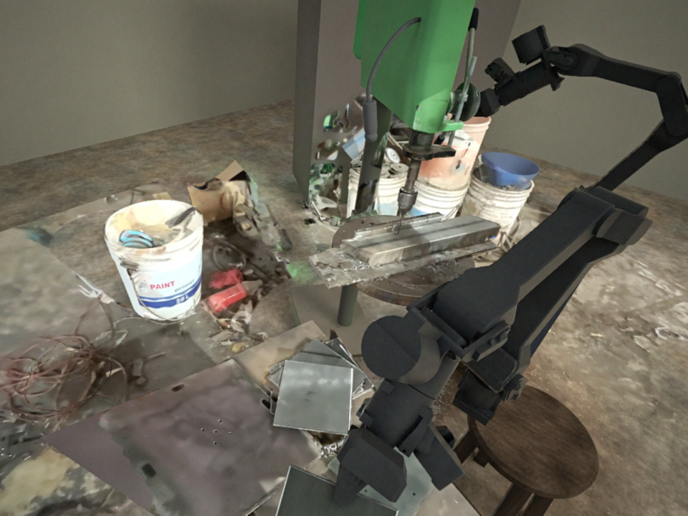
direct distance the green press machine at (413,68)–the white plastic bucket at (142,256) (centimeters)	103.6
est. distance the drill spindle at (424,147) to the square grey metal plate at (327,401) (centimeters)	53.8
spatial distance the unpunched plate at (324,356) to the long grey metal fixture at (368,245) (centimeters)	31.2
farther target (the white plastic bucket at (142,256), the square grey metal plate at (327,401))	white plastic bucket
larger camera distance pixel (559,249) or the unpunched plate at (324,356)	unpunched plate at (324,356)
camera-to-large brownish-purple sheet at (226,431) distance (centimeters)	58.8
